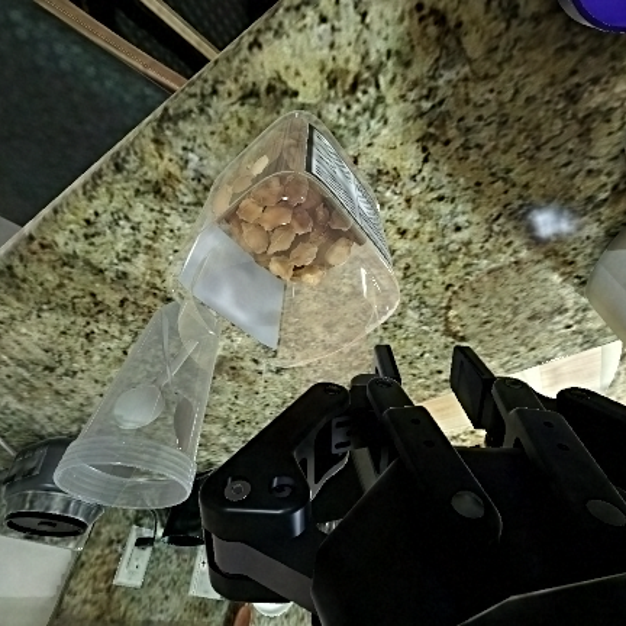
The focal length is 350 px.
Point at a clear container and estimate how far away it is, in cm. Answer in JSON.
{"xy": [289, 180], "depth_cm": 16.6}
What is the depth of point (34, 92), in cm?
52.5
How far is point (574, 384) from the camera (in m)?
0.691
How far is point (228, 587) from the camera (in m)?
0.076
